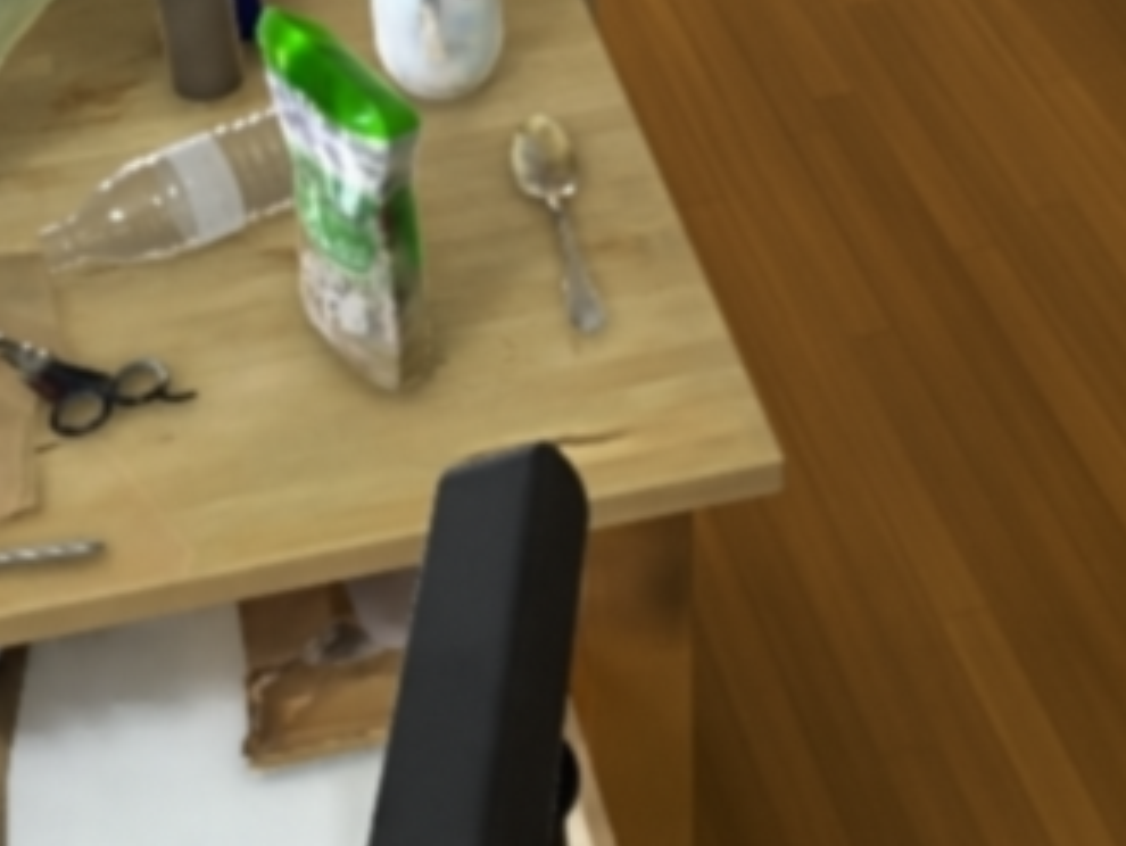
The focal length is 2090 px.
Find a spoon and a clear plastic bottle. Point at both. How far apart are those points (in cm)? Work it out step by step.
Spoon: at (537, 141), depth ≈ 125.1 cm
Clear plastic bottle: at (196, 199), depth ≈ 118.4 cm
Offset across the image ≈ 20.0 cm
Depth offset = 125.1 - 118.4 = 6.7 cm
Total distance = √(offset across the image² + depth offset²) = √(20.0² + 6.7²) = 21.1 cm
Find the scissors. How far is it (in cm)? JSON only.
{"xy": [39, 373], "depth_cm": 114.2}
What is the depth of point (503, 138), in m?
1.280
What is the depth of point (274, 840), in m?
1.132
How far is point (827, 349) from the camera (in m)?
2.376
